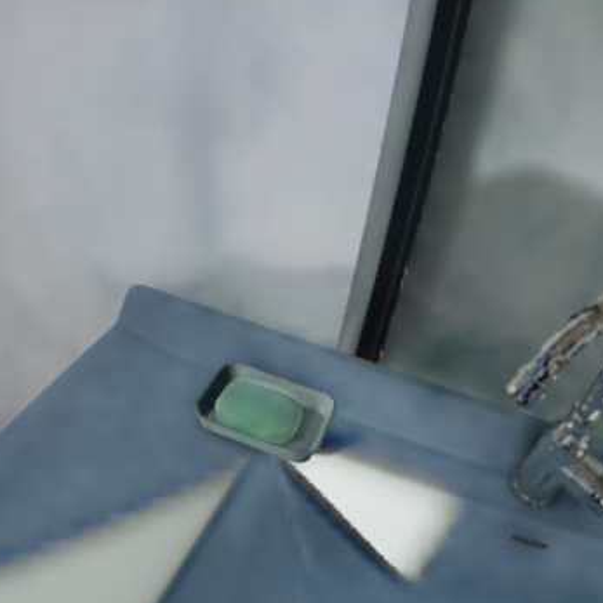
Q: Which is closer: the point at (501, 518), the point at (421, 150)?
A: The point at (501, 518)
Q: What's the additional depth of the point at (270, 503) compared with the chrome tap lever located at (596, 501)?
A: 0.091 m
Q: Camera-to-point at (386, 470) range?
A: 0.498 m
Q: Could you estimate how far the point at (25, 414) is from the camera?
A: 0.470 m
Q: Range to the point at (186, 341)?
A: 0.593 m
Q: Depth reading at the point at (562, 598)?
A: 0.460 m
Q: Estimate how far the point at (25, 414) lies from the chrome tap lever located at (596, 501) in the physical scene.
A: 0.551 m
